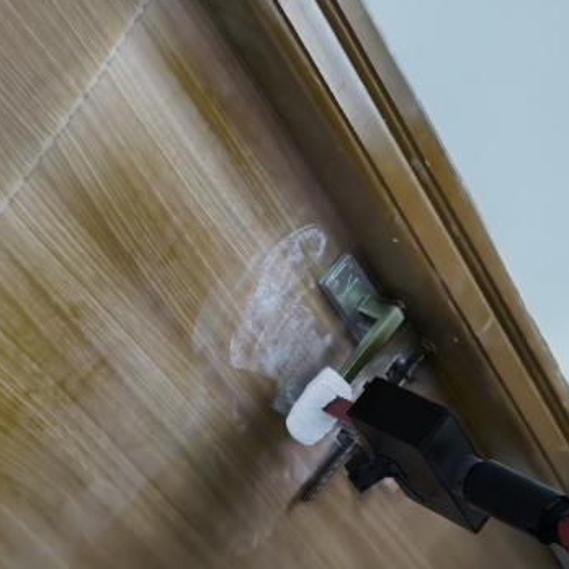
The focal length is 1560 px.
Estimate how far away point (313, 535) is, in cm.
161.7
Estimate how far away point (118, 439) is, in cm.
138.8
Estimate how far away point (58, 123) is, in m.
1.234
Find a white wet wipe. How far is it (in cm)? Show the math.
Position in the image: (324, 389)
Endpoints: (297, 439), (339, 377)
Size in pixels = sqrt((339 - 297)**2 + (439 - 377)**2) = 75 px
Actual size ~ 7.0 cm
Depth = focal length * actual size / size in pixels = 1560 * 7.0 / 75 = 145.6 cm
